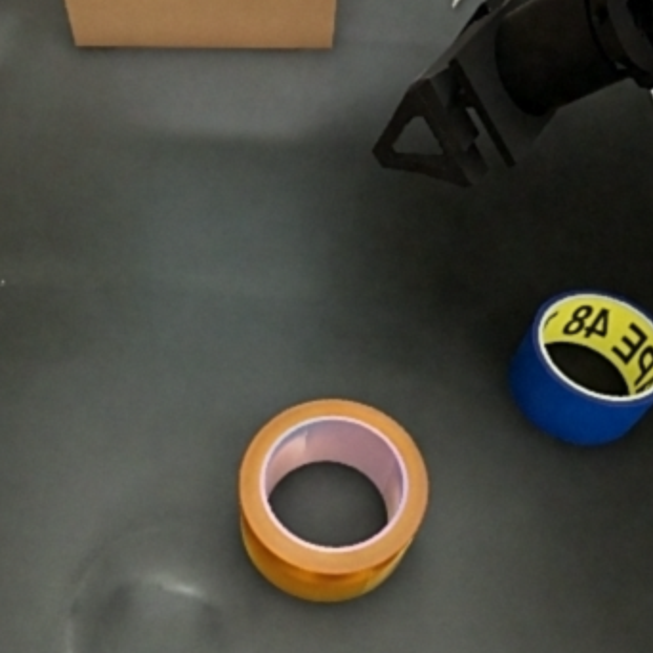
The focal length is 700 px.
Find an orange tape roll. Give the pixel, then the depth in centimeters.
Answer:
(337,430), 40.2 centimeters

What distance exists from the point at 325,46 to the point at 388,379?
371mm

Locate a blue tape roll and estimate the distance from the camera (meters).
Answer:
(598, 421), 0.432 meters

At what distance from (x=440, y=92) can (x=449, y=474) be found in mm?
221

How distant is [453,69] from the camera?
15.17 inches

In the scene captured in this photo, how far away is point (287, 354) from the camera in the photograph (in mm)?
482

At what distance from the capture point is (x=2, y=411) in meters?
0.438

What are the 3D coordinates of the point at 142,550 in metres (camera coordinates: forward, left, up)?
(0.390, 0.106, -0.130)

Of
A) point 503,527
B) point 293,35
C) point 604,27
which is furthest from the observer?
point 293,35

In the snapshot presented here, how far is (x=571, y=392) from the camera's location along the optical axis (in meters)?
0.422

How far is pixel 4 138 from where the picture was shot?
0.591 m

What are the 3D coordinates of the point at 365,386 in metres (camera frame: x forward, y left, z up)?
(0.471, -0.026, -0.042)

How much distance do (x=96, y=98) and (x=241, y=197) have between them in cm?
17.4

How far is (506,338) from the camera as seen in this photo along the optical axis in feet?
1.656

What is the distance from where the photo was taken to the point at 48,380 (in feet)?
1.489

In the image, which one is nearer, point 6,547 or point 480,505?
point 6,547

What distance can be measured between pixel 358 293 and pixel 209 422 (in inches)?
5.91

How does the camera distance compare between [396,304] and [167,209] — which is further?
[167,209]

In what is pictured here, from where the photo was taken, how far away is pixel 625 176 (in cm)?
62.0
